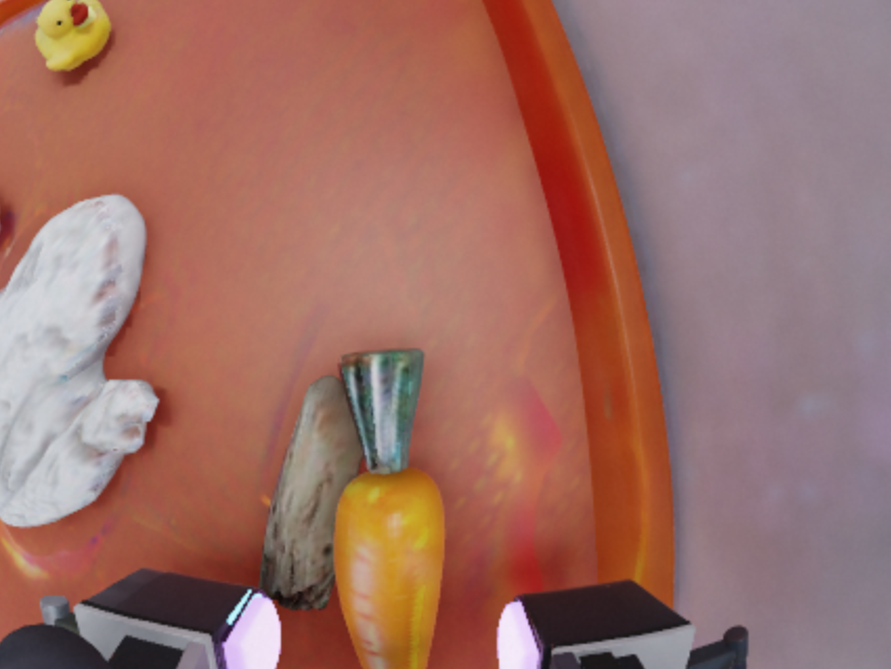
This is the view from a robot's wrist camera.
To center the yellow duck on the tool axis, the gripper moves 11.7 centimeters to the left and 17.6 centimeters up.
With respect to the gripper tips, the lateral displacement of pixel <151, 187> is 8.0 centimeters to the left.
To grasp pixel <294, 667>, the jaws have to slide left.
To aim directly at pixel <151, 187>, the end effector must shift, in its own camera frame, up.
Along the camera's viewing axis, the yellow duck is 11.7 centimeters out.
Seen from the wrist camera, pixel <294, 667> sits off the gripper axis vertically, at 4.2 centimeters down.
